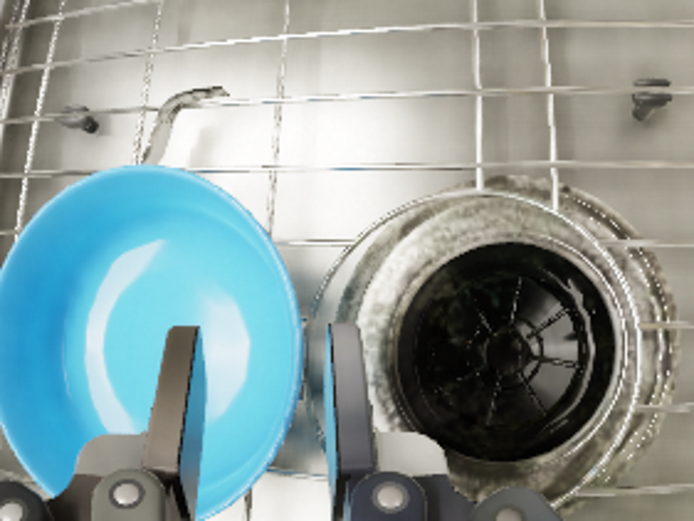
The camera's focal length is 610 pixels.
Question: distance camera the sink grid rack at (658, 87)
Give it in millimetres. Leave out the unit.
Answer: 193

Question: Give me the range from the camera to the utensil at (174, 102). Give it in millimetres. Leave out the unit.
Answer: 220

Question: Need the closer of the spot at (11, 127) and the spot at (650, 8) to the camera.
Answer: spot at (650, 8)

Question: Please report the distance between the lens and the spot at (58, 519). Give it in millimetres. Leave out the unit.
Answer: 87

Question: Estimate, in the real 3D scene, the distance from the utensil at (174, 102) to the spot at (598, 329). Give it in millimetres. Leave out the unit.
Answer: 183

